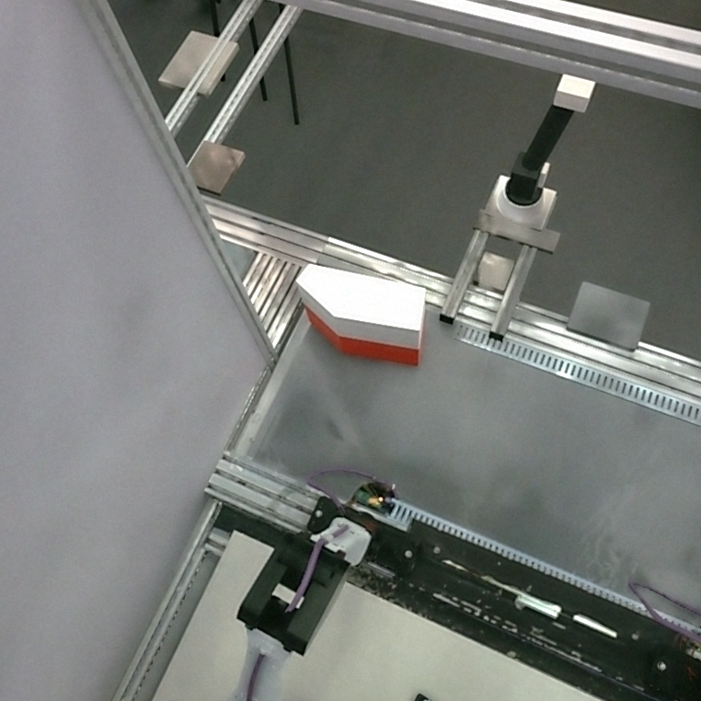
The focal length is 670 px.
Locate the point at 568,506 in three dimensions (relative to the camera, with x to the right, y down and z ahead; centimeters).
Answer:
(39.3, 28.2, 120.6)

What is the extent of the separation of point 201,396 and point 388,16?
2.572 ft

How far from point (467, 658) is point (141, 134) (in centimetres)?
95.5

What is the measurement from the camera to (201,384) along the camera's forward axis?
43.67 inches

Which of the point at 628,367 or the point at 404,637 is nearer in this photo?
the point at 404,637

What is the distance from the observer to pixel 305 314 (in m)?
1.398

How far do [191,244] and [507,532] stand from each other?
29.22 inches

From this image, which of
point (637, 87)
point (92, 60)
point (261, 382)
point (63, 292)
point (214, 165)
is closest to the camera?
point (637, 87)

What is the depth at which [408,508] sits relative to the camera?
1.228m

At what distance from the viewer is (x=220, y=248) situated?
987mm

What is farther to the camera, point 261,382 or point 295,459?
point 261,382

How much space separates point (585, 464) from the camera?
1233mm

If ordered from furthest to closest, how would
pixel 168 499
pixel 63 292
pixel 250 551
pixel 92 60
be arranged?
pixel 250 551 > pixel 168 499 > pixel 63 292 > pixel 92 60

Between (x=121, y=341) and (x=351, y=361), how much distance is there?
58.8 centimetres

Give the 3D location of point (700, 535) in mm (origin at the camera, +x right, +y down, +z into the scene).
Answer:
(613, 325, 1169)

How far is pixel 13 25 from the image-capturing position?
1.756 feet

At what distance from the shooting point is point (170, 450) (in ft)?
3.549

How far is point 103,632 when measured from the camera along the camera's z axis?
1.078 m

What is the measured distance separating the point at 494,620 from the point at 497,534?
0.470 ft

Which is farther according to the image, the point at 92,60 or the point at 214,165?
the point at 214,165

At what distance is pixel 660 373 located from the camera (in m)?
1.289

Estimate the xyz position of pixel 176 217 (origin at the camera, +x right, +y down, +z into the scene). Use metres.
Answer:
(-0.224, -0.171, 0.859)

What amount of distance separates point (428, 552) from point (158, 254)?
0.707 meters
